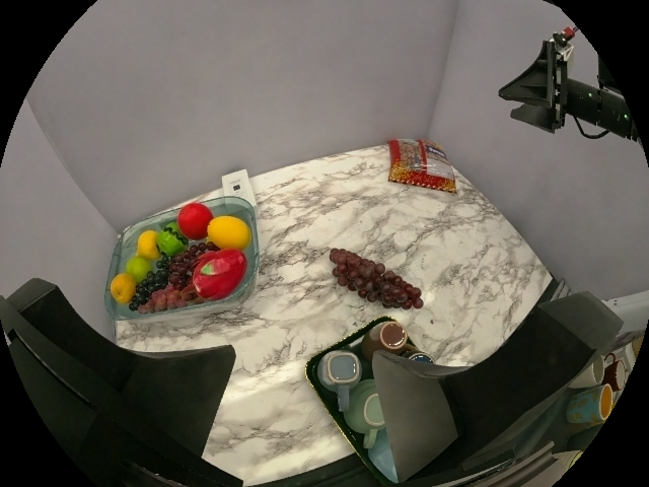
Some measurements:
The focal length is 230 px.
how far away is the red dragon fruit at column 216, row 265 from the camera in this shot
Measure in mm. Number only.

350

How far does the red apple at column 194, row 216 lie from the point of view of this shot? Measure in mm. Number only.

397

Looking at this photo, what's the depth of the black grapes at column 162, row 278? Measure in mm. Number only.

394

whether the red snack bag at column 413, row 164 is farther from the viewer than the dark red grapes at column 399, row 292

yes

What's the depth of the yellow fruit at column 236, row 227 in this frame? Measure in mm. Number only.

403

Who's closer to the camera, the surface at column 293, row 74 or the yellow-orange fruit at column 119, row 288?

yellow-orange fruit at column 119, row 288

